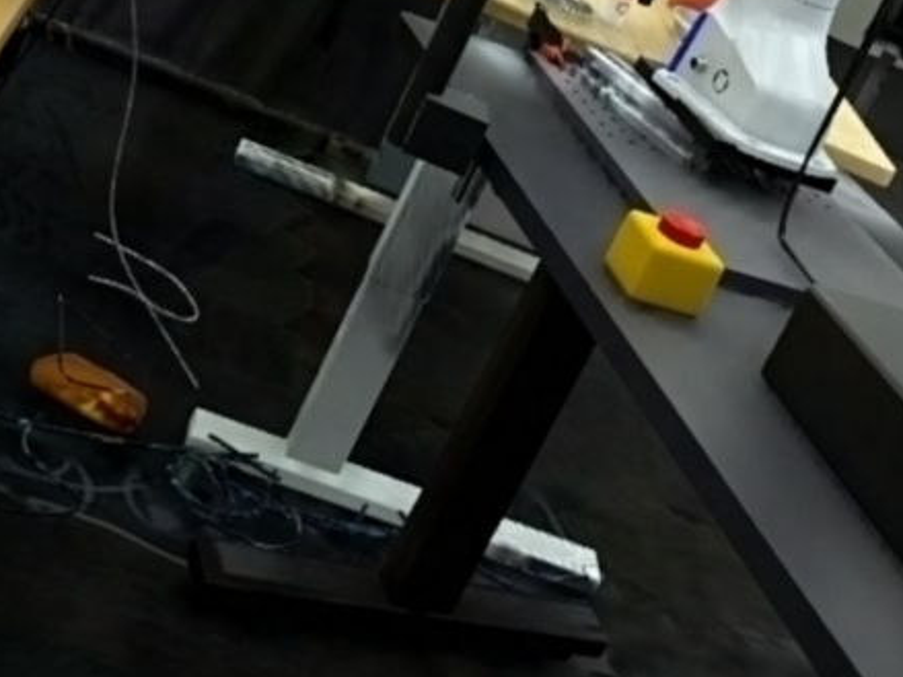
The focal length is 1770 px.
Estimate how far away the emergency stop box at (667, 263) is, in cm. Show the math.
Physical span ≈ 9.1 cm
Endpoints: (616, 236), (713, 287)
Apparent span = √((713 − 616)² + (287 − 236)²) = 110 px
Distance = focal length × physical span / apparent span = 1770 × 9.1 / 110 = 146.4 cm
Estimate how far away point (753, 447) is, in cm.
128.9
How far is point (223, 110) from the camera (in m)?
3.481
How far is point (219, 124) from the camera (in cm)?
342.2
